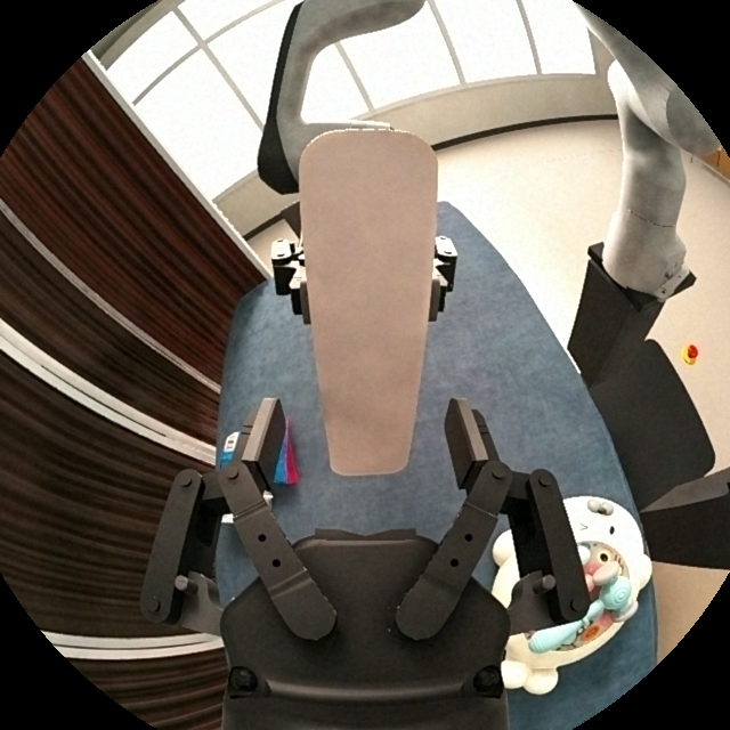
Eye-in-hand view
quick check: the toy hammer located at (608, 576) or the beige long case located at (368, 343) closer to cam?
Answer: The beige long case.
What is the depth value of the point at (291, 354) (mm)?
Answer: 614 mm.
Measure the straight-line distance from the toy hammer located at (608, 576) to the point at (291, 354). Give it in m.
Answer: 0.652 m.
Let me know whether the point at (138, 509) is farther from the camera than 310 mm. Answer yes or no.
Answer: Yes.
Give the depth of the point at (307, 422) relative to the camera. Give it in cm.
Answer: 50.6 cm.
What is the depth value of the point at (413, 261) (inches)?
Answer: 4.4 in.
